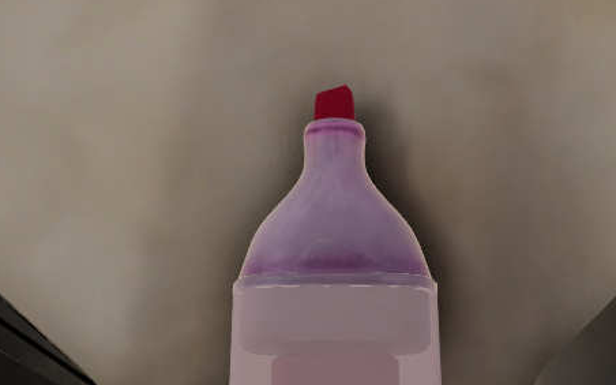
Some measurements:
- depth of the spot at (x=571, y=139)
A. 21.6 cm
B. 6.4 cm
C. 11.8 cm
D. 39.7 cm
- C
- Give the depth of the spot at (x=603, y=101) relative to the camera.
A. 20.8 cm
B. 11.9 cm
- B
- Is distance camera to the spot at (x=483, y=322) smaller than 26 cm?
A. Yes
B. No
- A
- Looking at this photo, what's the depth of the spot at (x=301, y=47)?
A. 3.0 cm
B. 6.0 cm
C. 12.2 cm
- C
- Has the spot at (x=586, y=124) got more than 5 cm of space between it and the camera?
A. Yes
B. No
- A
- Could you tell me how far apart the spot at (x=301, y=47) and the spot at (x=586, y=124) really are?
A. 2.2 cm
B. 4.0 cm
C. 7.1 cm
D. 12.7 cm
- B
